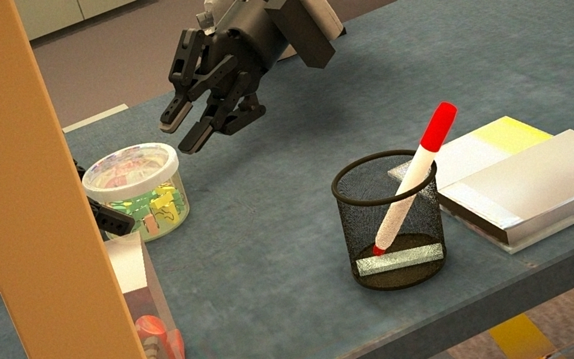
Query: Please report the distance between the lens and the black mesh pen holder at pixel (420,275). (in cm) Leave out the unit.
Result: 86.4
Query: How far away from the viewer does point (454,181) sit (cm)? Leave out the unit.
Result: 99.3
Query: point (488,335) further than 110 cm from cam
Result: yes
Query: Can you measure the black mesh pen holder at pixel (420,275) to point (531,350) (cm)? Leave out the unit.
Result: 115.2
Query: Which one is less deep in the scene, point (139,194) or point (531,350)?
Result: point (139,194)
